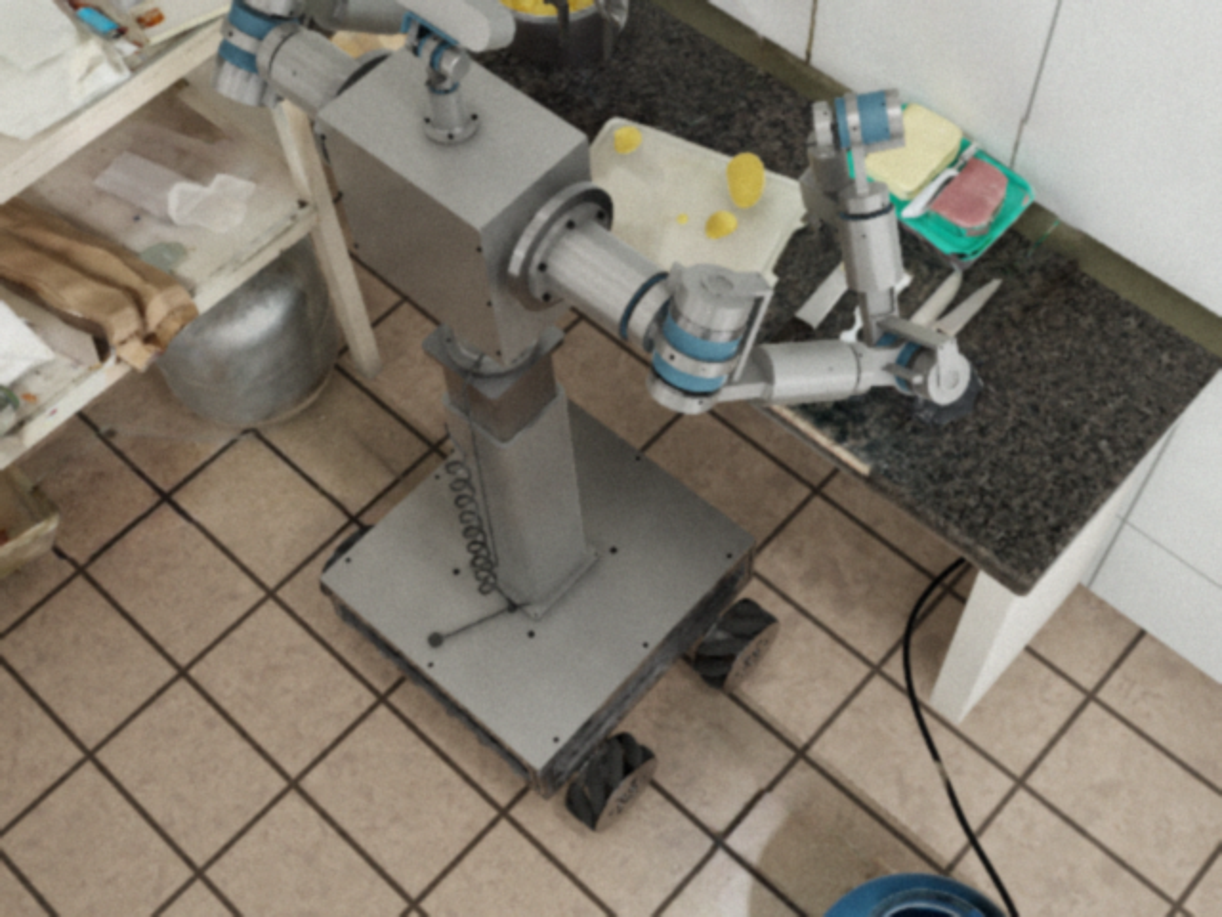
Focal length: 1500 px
- distance between the pink ham block at column 969, row 203 and the knife at column 928, row 316: 18cm.
- breadth of the pink ham block at column 969, row 203: 9cm.
- approx. length of the pink ham block at column 969, row 203: 12cm.
- the brown paper bag at column 65, row 262 z-depth: 267cm.
